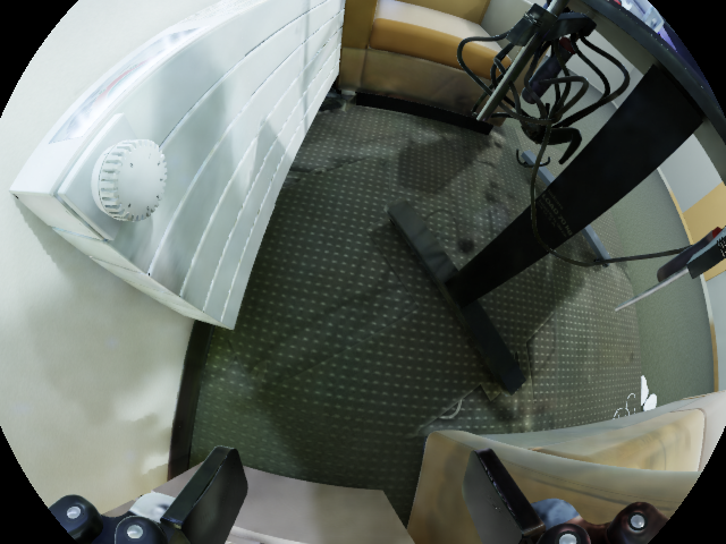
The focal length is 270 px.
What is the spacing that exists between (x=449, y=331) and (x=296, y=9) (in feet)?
2.771

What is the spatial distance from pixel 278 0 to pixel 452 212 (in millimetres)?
780

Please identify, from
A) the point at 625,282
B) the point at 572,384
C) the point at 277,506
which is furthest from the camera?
the point at 625,282

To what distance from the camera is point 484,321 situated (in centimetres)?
66.1

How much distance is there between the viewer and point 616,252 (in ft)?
3.213

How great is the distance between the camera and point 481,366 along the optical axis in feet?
2.224

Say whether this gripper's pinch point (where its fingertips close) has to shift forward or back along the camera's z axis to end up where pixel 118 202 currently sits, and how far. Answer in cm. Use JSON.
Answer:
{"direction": "forward", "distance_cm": 4.4}

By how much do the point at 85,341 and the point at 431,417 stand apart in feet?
2.376

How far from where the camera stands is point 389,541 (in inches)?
9.85

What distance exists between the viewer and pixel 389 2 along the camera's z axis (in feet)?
2.656

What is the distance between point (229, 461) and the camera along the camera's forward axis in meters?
0.061

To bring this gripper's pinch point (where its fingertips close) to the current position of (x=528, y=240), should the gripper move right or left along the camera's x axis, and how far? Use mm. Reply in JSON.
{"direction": "right", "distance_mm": 277}

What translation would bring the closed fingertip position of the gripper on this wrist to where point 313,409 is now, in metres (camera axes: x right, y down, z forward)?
(-0.115, 0.265, 0.509)

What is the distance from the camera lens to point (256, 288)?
0.681 meters

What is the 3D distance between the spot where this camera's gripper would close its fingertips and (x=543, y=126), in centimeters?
37.2

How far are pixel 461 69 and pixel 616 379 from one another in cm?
140.2

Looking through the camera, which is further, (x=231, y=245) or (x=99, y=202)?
(x=231, y=245)

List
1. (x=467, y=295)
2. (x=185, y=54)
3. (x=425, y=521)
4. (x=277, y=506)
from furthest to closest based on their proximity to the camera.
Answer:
(x=467, y=295) → (x=425, y=521) → (x=277, y=506) → (x=185, y=54)

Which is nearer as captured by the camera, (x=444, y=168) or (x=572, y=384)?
(x=572, y=384)

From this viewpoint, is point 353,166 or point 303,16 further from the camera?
point 353,166

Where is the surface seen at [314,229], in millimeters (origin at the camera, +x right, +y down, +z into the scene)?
(-139, -123, 770)

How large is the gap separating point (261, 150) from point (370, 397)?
1.945 ft

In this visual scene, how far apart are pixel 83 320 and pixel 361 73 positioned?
3.677 ft

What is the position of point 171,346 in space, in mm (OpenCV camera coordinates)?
(-382, 148, 435)

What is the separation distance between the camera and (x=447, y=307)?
0.732 meters

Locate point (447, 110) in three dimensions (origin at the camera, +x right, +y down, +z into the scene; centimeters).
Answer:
(36.6, -70.0, 99.5)

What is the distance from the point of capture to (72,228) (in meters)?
0.135
